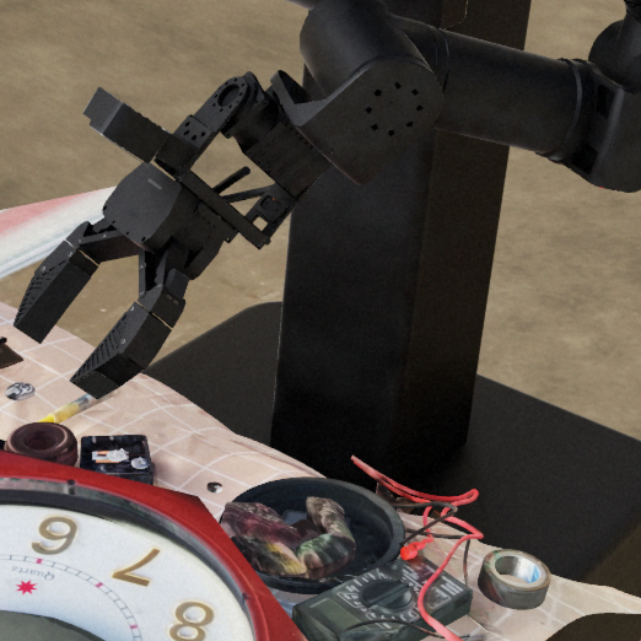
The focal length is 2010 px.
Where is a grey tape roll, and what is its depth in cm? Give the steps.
Location: (493, 569)
Opposite edges: (480, 569), (547, 589)
Size in pixels = √((547 - 480)² + (589 - 569)²) = 70 px
Physical size ≈ 5.7 cm
Distance from the camera = focal length × physical size / size in pixels = 2010 × 5.7 / 70 = 163.7 cm
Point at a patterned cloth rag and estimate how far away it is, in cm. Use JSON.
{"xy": [265, 551], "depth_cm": 157.3}
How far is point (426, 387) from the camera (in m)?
2.05
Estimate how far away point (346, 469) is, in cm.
206.7
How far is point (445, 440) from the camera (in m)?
2.14
